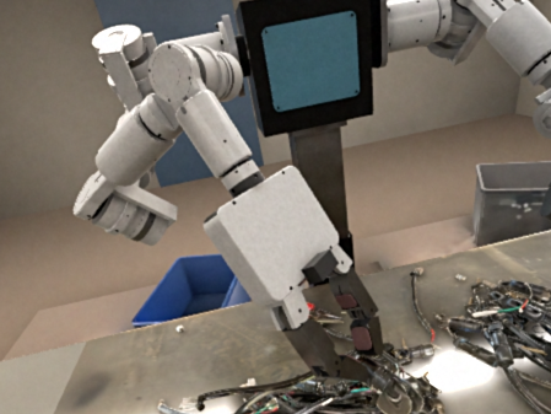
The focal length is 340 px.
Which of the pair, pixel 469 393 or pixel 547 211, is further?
pixel 547 211

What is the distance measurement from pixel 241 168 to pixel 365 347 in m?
0.292

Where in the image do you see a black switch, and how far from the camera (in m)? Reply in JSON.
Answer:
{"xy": [514, 284], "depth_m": 0.697}

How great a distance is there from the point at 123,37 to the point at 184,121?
0.486m

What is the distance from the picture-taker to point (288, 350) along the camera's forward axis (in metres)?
0.665

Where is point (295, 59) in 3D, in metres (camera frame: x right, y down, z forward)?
(0.043, -0.327, 0.814)

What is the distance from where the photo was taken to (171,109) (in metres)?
0.502

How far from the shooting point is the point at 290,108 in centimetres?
85.2

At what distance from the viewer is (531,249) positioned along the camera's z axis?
2.722 feet

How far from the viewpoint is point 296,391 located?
0.569 m

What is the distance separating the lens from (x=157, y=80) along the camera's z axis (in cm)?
43.1

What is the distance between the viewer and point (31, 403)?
65.1 cm

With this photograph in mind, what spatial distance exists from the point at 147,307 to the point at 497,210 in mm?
2066

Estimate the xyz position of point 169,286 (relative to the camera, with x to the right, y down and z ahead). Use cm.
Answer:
(-62.3, 47.6, 197.4)

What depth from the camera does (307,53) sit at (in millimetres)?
814

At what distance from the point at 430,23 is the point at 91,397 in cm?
110.6

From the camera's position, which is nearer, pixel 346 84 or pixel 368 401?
pixel 368 401

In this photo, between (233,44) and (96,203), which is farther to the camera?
(233,44)
